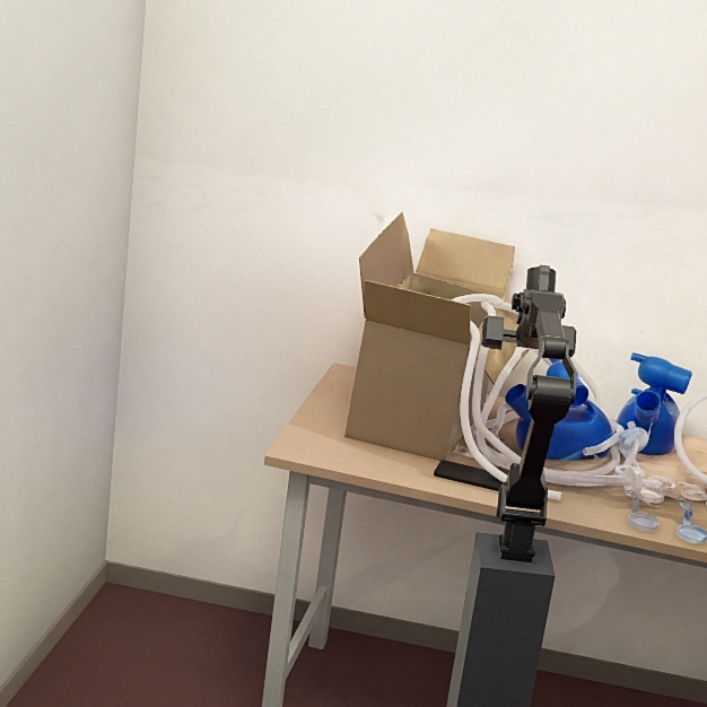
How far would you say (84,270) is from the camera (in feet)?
11.342

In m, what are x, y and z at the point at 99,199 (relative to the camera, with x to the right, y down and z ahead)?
(-0.579, -0.352, 3.468)

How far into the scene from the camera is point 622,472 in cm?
320.8

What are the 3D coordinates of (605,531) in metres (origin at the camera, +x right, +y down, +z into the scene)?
(0.502, 0.354, 3.026)

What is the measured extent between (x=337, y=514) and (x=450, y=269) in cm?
67.7

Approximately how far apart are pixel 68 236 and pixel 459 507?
103.9cm

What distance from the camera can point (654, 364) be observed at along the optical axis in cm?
342.0

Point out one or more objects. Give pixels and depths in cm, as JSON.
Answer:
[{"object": "white tube", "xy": [625, 480], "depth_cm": 313.2}, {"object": "dark phone", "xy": [459, 474], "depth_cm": 316.5}]

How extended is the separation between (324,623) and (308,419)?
72.0 centimetres

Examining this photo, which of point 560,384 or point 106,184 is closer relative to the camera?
point 560,384

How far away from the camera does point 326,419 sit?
3372mm

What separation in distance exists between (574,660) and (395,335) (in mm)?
1170

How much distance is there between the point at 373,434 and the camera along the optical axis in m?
3.268

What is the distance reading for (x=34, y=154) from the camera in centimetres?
305.1

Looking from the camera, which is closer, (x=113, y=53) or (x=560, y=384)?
(x=560, y=384)

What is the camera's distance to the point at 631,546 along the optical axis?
302.3 centimetres

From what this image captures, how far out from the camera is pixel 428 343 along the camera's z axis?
3.170 metres

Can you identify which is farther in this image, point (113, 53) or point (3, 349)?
point (113, 53)
